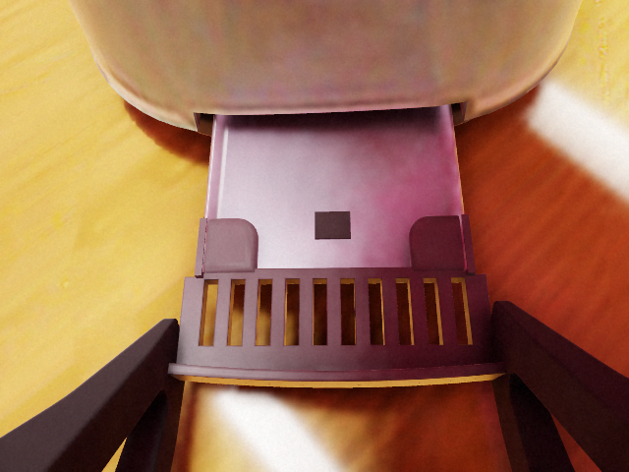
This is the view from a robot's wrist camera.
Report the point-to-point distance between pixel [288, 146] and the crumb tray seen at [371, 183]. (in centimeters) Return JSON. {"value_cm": 2.4}
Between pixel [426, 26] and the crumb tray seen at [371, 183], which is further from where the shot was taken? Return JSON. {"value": "crumb tray seen at [371, 183]"}
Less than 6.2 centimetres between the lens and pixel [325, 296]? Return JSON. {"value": false}
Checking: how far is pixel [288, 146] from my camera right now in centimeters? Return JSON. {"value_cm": 13.3}
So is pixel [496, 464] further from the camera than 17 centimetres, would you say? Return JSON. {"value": false}
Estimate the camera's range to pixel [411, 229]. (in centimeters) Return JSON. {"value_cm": 12.0}
